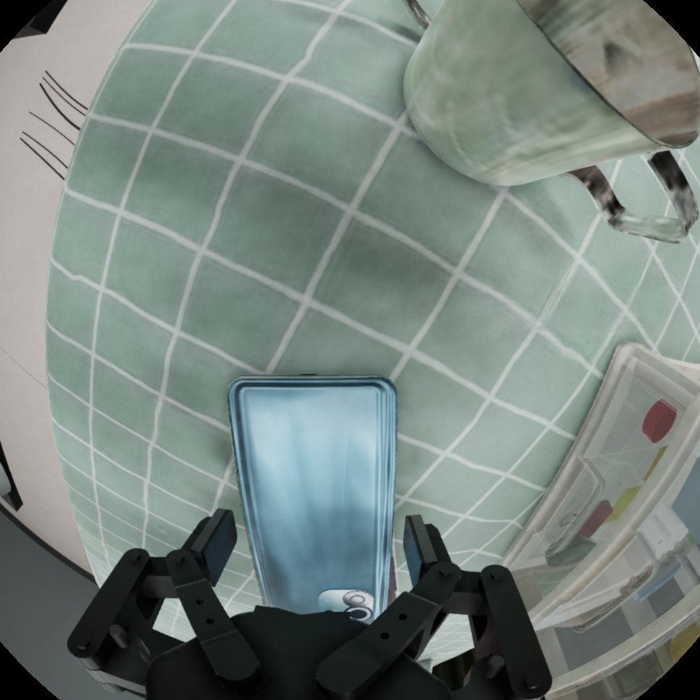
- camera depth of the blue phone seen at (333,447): 13.0 cm.
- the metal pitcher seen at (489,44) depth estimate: 3.6 cm.
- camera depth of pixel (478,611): 8.2 cm.
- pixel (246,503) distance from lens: 13.5 cm.
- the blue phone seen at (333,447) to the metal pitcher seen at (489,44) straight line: 14.2 cm.
